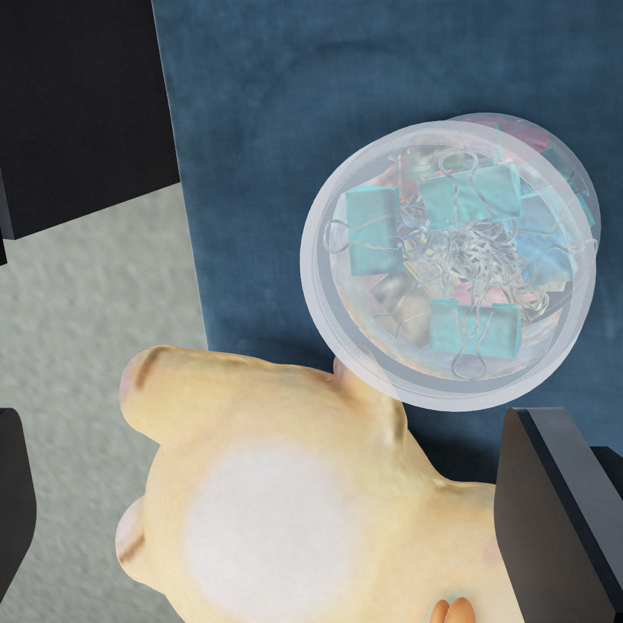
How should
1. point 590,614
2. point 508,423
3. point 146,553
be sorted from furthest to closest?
1. point 146,553
2. point 508,423
3. point 590,614

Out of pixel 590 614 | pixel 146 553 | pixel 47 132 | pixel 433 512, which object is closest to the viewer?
pixel 590 614

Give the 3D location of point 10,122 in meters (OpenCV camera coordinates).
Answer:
(-0.171, -0.107, 0.417)

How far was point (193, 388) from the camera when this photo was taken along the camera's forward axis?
0.287 m

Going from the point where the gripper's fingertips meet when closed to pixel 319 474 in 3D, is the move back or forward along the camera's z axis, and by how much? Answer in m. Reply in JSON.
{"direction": "forward", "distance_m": 0.172}

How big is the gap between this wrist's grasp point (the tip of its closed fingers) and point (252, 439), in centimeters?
18.3

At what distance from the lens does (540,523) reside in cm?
8.4

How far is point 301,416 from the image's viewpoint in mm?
286

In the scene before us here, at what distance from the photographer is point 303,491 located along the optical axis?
27.2 centimetres

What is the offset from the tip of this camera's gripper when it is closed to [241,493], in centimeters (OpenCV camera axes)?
(-2.0, 4.7, 17.4)

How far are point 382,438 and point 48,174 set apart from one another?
27.9cm

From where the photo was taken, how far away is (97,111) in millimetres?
480

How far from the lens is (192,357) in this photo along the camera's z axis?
0.969 ft

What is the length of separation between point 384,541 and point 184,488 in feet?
0.265

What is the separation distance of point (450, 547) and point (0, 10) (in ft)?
1.183

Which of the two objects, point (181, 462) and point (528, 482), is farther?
point (181, 462)

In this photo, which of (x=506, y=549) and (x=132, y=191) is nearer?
(x=506, y=549)

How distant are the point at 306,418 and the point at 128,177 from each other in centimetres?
29.5

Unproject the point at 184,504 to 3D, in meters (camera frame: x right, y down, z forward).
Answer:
(-0.050, 0.076, 0.287)

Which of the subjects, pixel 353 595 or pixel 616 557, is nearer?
pixel 616 557

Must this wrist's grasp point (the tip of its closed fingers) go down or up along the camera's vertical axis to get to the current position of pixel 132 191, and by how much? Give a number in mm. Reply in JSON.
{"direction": "up", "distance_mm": 106}

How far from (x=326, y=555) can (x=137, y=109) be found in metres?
0.360

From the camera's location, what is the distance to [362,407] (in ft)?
0.975

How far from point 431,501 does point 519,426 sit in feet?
0.697

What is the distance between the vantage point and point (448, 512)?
0.954ft

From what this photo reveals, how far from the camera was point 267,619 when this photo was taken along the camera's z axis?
0.910 ft

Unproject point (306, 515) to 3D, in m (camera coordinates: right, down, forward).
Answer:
(-0.002, 0.075, 0.270)
